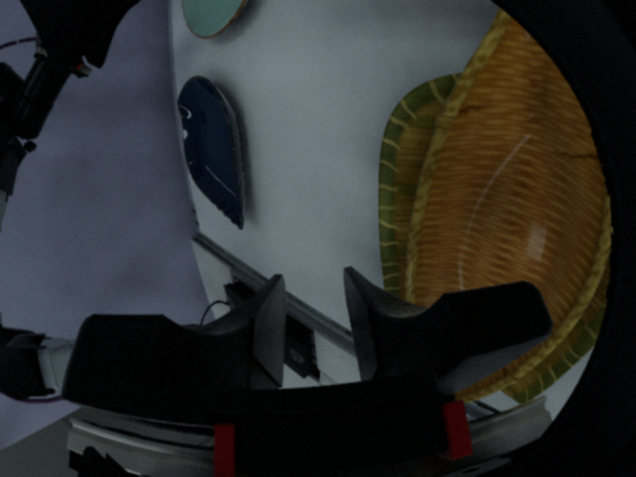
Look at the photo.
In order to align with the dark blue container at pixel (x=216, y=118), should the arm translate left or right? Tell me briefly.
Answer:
I'd say left.
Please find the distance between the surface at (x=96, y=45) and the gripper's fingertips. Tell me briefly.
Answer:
Roughly 338 mm.
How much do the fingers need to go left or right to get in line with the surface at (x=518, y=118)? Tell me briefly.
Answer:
My estimate is 100 mm to the right.
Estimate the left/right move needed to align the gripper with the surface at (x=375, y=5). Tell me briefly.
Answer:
52 mm to the right, approximately.
